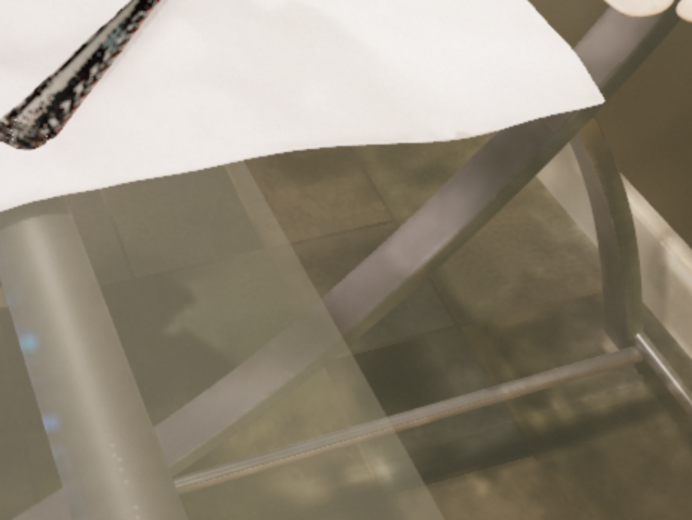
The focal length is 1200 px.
The depth at the silver spoon located at (x=24, y=128) is 29.3 cm.
The distance from the spot at pixel (x=155, y=58) to the silver spoon located at (x=24, y=128) is 4.5 cm.
Between the spot at pixel (x=23, y=54) and the spot at pixel (x=286, y=88), the distance is 7.4 cm.
Taking depth into account, the spot at pixel (x=468, y=124) and the spot at pixel (x=456, y=73) are 1.9 cm apart.
